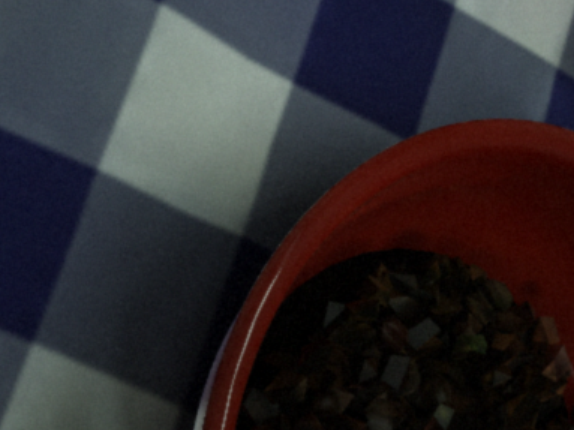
Input: What is the distance between the camera and the spot at pixel (273, 339) in centimeters? A rough figure will do.
Output: 29 centimeters
Input: What's the depth of the spot at pixel (264, 197) in this frame in centimeters? A rough figure will do.
Output: 31 centimeters
Input: The spot at pixel (547, 391) vs the spot at pixel (6, 23): is the first one nearer the camera?
Output: No
Input: Range to the spot at pixel (60, 56) in centimeters? A rough figure will do.
Output: 28 centimeters
Input: distance camera the spot at pixel (355, 300)
In centimeters, please. A rough figure will do.
Output: 31 centimeters
Input: Determine whether the spot at pixel (363, 105) is located at a distance greater than 20 centimeters from the camera.
Output: Yes
Input: Distance between the spot at pixel (355, 300) and the spot at pixel (547, 391) please
In centimeters, please. A rough figure will do.
Output: 6 centimeters
